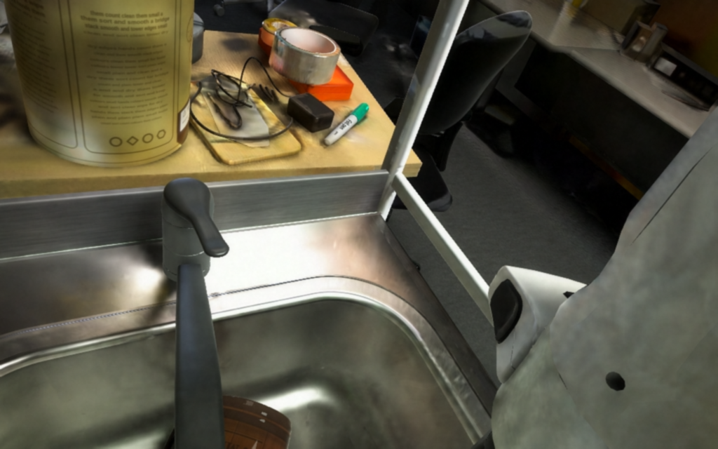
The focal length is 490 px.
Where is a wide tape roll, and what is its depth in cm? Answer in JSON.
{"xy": [292, 56], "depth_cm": 73.6}
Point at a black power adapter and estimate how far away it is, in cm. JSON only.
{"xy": [305, 116], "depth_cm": 71.3}
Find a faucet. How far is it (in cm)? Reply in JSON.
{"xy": [197, 388], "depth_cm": 27.2}
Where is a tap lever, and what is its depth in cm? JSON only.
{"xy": [183, 196], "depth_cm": 41.6}
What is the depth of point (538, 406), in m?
0.161
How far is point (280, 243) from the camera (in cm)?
55.3
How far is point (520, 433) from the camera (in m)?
0.167
